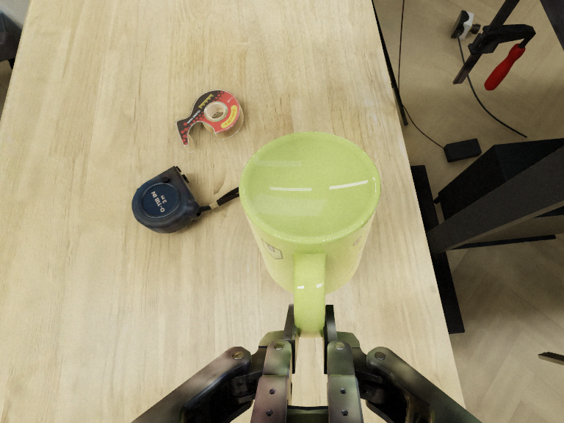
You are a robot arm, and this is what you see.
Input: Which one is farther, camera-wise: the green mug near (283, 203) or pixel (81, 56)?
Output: pixel (81, 56)
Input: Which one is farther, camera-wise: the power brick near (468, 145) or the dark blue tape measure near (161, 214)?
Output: the power brick
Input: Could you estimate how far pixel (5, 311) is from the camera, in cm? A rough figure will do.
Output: 33 centimetres
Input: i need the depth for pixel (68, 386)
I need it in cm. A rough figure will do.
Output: 30 centimetres
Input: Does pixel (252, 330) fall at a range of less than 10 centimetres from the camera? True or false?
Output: false
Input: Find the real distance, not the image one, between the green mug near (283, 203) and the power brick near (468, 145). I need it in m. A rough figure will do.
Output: 1.13 metres
